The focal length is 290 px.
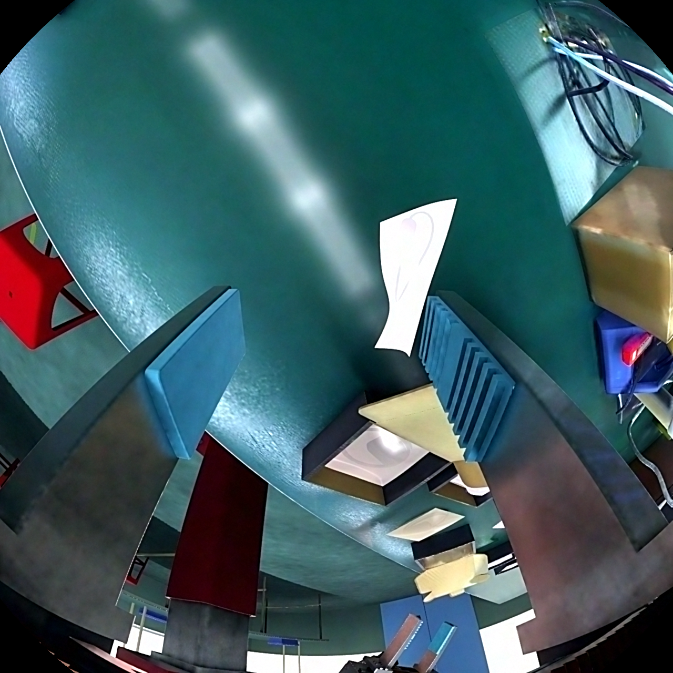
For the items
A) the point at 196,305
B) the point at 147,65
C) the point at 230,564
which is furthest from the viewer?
the point at 230,564

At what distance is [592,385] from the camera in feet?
0.831

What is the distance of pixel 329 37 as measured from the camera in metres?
0.109

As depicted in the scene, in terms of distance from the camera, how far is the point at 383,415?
0.180 m

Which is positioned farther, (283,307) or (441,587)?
(441,587)

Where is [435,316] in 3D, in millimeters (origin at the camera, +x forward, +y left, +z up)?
(76, -27, 5)

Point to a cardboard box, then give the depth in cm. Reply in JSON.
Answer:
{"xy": [398, 413], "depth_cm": 17.3}

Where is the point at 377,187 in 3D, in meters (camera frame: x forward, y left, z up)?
(0.158, -0.024, 0.088)

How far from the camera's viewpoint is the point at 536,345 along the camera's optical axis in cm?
21.9

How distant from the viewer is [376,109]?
0.134 metres

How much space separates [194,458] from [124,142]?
5.215ft

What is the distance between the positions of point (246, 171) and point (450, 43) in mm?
157

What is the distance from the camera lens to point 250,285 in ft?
0.600

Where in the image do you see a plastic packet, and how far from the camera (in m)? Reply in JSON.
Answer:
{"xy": [409, 261], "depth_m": 0.169}

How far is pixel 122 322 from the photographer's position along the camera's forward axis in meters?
0.188

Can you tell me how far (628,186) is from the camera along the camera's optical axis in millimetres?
134

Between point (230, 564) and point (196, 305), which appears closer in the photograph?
point (196, 305)

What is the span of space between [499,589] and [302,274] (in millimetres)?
1928

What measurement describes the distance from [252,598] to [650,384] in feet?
2.329
